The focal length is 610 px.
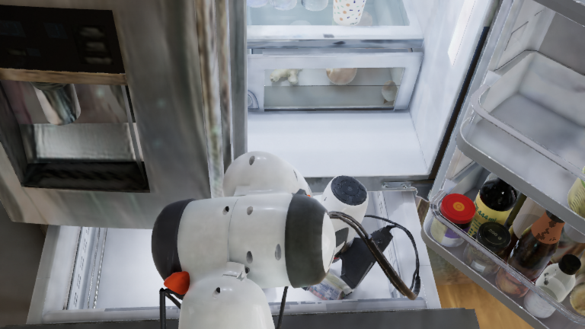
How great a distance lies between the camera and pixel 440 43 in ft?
4.05

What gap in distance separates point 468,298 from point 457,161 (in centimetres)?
115.2

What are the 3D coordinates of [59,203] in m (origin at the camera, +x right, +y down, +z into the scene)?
(-0.452, 0.076, 1.179)

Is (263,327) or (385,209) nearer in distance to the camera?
(263,327)

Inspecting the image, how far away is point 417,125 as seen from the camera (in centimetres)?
141.1

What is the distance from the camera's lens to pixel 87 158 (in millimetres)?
1171

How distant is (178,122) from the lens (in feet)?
3.29

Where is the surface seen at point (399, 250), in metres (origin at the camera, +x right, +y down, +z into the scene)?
(0.238, 0.192, 1.349)

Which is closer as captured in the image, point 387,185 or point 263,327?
point 263,327

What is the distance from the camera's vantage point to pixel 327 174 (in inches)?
52.45

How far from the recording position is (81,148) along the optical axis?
3.798ft

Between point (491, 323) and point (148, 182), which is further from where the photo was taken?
point (491, 323)

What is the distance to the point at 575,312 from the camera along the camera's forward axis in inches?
43.21

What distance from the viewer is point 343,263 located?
3.914 ft

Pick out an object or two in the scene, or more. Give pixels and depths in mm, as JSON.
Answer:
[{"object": "sauce bottle", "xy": [538, 251], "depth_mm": 997}, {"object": "fridge drawer", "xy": [398, 67], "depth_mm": 1395}]

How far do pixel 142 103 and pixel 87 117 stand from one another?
207 millimetres

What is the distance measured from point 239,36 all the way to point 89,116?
1.080 ft

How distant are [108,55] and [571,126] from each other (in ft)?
2.48
